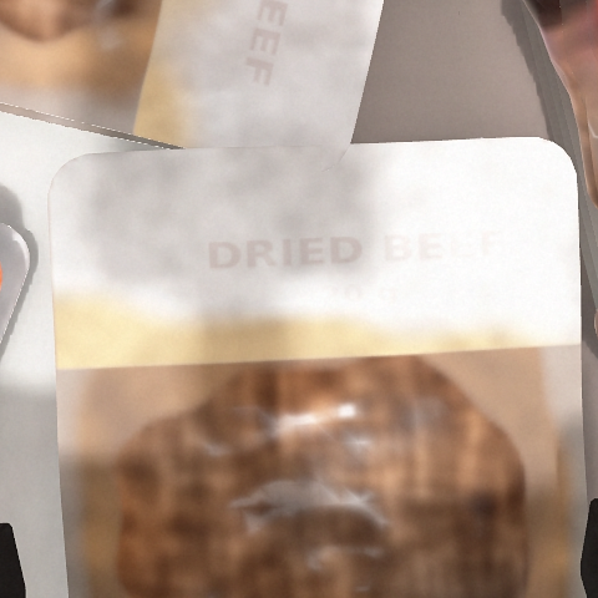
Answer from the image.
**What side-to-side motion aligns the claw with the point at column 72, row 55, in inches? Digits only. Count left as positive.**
1.3

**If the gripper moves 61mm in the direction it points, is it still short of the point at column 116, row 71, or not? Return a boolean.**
false

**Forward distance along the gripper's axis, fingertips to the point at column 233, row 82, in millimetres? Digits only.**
32

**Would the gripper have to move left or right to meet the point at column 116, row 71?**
left

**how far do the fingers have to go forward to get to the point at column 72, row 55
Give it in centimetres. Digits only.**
3.4

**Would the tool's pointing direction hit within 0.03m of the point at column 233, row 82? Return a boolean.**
false

